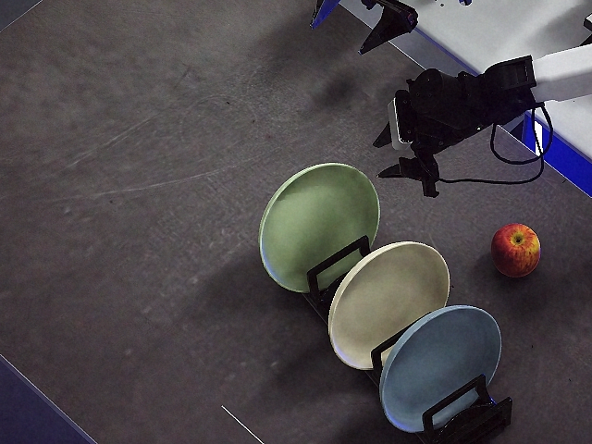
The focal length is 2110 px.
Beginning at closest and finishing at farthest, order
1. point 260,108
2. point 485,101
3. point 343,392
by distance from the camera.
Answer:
1. point 485,101
2. point 343,392
3. point 260,108

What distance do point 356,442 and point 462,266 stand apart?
314 millimetres

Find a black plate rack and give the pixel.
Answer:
(455,429)

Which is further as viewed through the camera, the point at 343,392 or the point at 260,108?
the point at 260,108

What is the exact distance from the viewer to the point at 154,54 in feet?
10.584

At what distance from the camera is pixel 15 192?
310.6 cm

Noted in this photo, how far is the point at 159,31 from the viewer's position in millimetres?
3247

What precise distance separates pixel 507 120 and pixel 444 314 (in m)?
0.273

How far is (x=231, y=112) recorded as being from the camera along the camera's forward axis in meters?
3.167

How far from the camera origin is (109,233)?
3065 millimetres

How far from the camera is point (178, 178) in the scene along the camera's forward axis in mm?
3110

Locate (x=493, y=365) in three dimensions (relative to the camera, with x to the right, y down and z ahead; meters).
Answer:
(0.270, 0.197, 2.881)

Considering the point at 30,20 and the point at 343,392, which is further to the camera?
the point at 30,20

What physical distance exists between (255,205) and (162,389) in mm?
323

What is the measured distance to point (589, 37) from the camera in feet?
10.530

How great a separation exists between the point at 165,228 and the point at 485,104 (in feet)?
1.871

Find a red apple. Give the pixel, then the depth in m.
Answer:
(519, 241), 2.973 m

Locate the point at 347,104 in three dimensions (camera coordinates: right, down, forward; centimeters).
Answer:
(7.7, -17.7, 316.8)

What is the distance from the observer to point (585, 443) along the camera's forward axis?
287.1 cm
